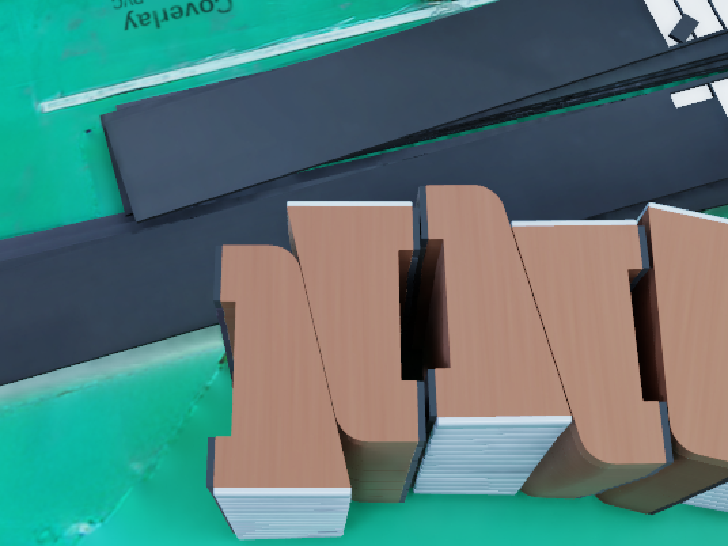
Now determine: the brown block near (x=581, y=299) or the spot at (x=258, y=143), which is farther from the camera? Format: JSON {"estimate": "spot at (x=258, y=143)"}
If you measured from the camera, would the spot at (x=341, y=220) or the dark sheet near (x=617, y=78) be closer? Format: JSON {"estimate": "spot at (x=341, y=220)"}
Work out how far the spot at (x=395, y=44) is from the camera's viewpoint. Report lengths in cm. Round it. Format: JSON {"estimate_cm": 99}
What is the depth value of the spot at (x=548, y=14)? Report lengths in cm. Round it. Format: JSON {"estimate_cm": 100}
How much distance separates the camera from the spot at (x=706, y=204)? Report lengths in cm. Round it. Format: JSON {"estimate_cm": 95}
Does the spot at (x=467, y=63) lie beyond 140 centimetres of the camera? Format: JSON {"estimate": false}
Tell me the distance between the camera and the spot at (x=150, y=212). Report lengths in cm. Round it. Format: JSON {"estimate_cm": 92}
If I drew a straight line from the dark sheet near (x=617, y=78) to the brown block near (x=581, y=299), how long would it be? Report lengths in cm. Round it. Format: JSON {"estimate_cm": 36}
